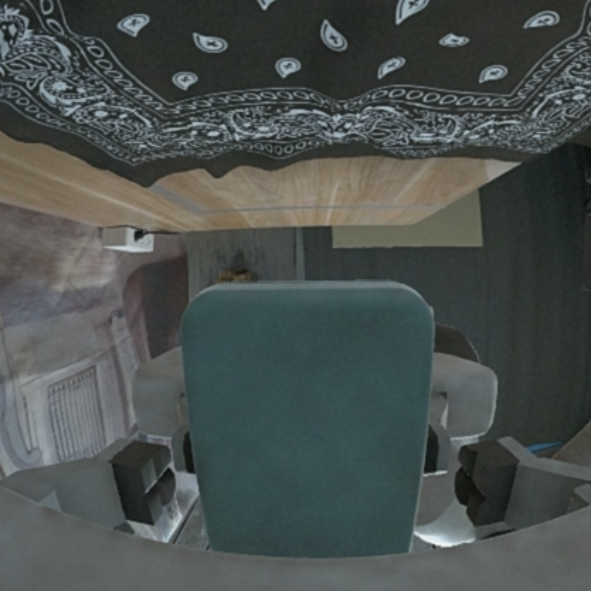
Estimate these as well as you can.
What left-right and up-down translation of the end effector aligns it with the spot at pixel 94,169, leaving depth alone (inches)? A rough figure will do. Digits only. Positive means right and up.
-10, 7
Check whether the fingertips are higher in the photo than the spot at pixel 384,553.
yes
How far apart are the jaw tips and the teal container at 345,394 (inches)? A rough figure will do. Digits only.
1
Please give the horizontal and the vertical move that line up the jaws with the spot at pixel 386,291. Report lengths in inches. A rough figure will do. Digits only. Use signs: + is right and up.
1, 2
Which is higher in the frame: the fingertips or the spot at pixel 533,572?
the fingertips
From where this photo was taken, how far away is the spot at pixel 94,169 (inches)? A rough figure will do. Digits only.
13
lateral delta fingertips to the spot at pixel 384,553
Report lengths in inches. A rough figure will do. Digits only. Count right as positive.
1
